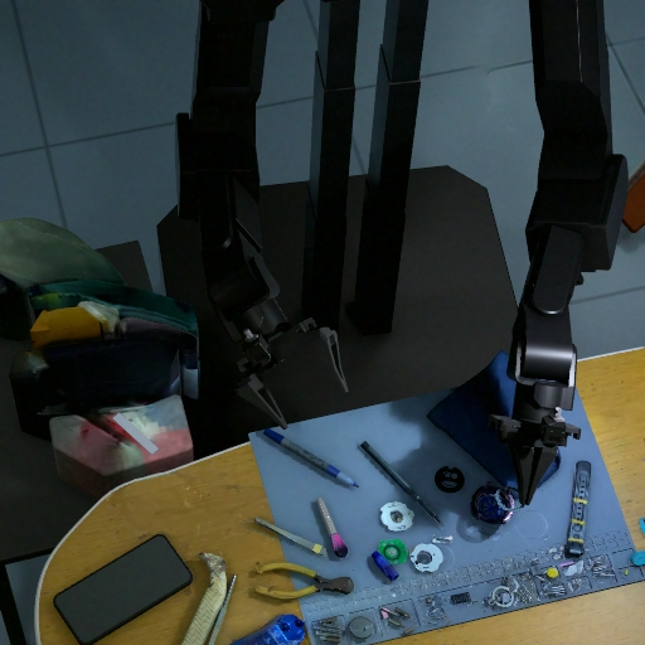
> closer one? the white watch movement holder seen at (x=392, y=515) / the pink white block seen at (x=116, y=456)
the white watch movement holder
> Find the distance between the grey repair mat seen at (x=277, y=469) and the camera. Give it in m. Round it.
2.3 meters
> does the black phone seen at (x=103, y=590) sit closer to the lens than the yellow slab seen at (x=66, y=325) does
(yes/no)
yes
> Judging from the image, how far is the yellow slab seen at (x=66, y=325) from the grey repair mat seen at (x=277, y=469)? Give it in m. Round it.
0.5 meters
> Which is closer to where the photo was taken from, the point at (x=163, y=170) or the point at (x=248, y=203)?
the point at (x=248, y=203)
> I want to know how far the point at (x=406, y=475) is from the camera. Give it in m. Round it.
2.3 meters
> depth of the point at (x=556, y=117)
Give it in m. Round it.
2.4 meters
